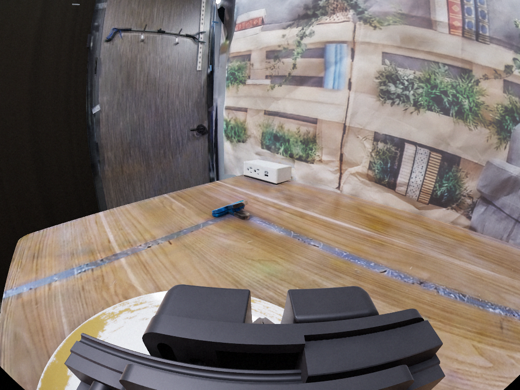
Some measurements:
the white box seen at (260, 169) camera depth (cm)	66.5
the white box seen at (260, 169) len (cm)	15.2
